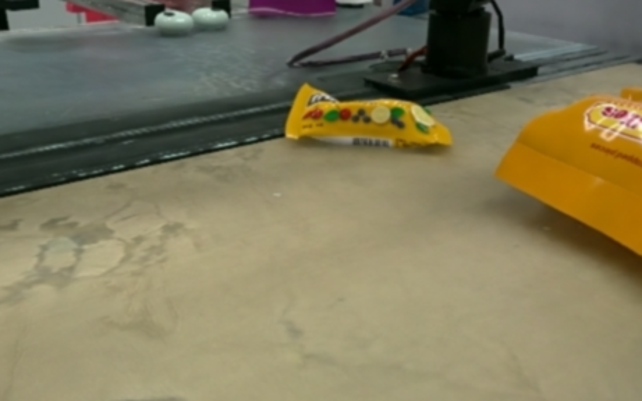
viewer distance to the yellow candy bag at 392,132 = 57.6 cm
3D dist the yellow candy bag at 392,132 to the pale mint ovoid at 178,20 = 50.3 cm
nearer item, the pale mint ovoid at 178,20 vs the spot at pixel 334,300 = the spot at pixel 334,300
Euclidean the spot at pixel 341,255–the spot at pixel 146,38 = 65.5 cm
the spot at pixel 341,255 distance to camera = 40.4 cm
